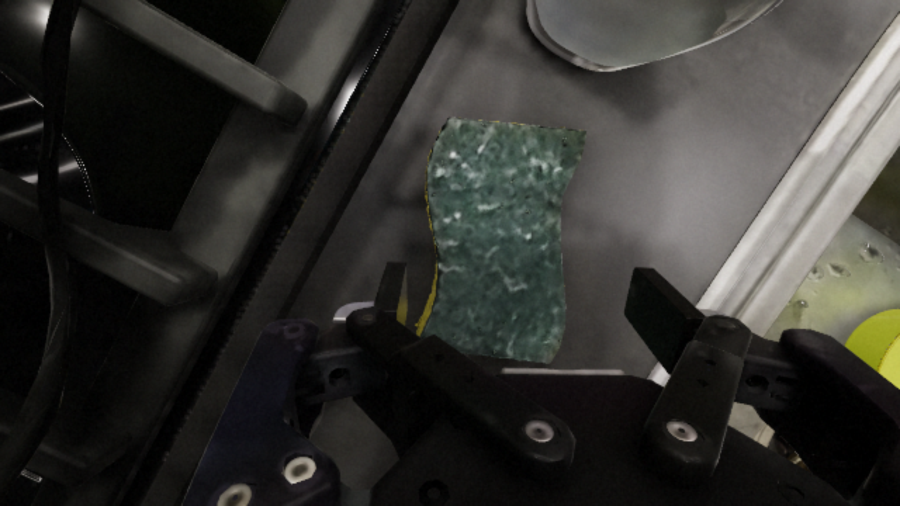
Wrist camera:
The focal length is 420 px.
Q1. which way in the cam pic up or down so the jaws face pixel 14,9
A1. It's up.

Q2. I need the approach-axis distance from the fingertips to pixel 186,177.
A2. Around 1.9cm to go.

Q3. How far apart are the jaw tips and pixel 805,214?
A3. 16.4cm from the fingertips.

Q4. hmm, pixel 186,177... left of my hand or right?
A4. For pixel 186,177, it's left.

Q5. what is distance of pixel 14,9 to the camera
A5. Around 16.4cm.

Q6. Tell me the sideways distance I'd have to cover to line up with pixel 14,9.
A6. That's 19.4cm left.

